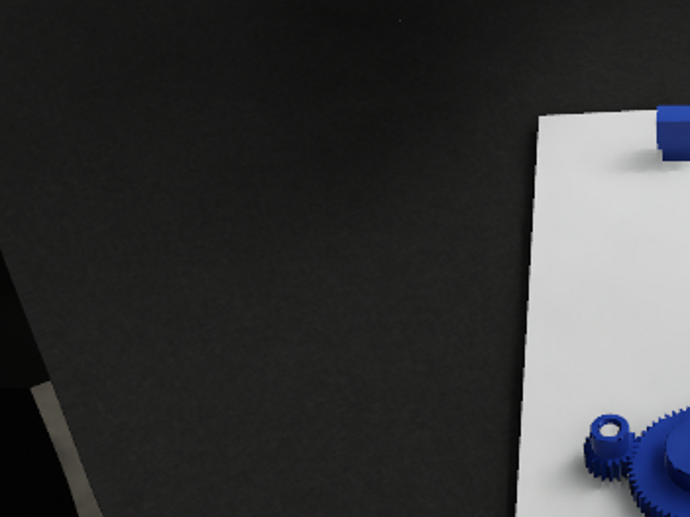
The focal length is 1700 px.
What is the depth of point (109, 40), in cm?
93.9
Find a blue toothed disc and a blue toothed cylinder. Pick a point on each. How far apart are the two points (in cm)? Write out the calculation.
Blue toothed disc: pixel (659, 470), depth ≈ 66.6 cm
Blue toothed cylinder: pixel (600, 459), depth ≈ 67.2 cm
Gap across the image ≈ 2.3 cm
Depth gap = 67.2 - 66.6 = 0.6 cm
Distance = √(gap across the image² + depth gap²) = √(2.3² + 0.6²) = 2.4 cm
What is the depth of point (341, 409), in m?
0.731
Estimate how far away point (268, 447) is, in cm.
72.0
